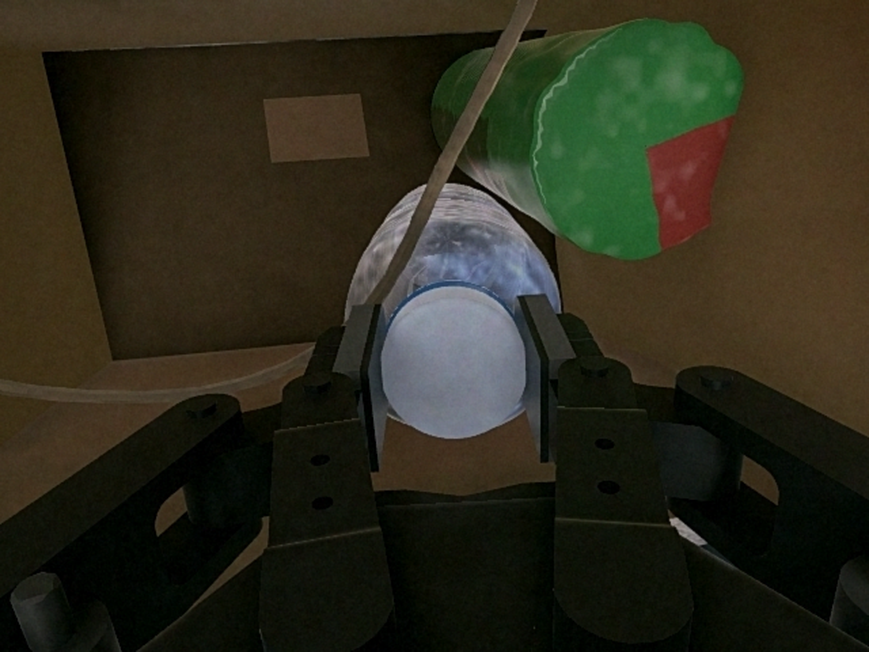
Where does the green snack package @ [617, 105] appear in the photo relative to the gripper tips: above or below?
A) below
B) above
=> B)
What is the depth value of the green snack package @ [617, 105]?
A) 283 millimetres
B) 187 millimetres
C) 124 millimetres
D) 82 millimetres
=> B)
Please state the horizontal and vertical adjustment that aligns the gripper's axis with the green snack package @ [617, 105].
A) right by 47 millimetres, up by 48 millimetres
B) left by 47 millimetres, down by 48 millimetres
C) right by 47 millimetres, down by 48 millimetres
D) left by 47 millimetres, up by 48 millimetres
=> A)
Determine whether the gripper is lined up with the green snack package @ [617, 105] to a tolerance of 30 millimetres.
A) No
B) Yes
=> A)
